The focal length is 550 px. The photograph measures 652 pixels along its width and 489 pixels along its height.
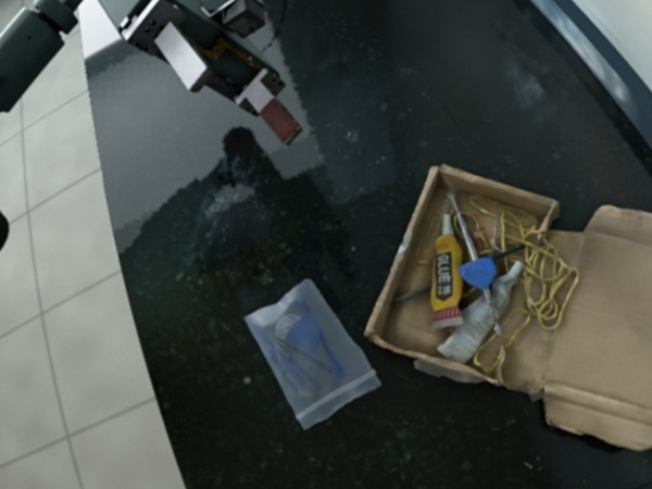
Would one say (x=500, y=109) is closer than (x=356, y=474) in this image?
No

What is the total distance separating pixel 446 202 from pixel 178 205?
0.932ft

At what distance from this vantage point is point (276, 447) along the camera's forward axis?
46.4 cm

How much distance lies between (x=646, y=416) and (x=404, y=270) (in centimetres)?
25.3

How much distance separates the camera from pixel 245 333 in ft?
1.679

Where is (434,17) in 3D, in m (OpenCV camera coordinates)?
(0.128, -0.280, 0.624)

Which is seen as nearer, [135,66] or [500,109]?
[500,109]

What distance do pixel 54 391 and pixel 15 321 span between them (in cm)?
30.0

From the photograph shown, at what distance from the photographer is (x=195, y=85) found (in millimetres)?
314

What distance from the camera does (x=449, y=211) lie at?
1.687ft

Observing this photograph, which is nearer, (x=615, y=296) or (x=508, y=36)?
(x=615, y=296)

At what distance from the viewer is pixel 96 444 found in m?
1.346

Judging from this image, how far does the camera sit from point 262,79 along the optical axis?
0.425 m

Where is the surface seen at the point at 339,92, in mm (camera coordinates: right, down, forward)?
(14, -171, 601)

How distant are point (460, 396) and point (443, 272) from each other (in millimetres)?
110

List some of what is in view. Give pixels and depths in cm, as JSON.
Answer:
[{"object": "zip bag", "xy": [325, 348], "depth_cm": 47.8}]

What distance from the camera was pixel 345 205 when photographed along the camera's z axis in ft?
1.784

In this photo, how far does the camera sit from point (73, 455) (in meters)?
1.346
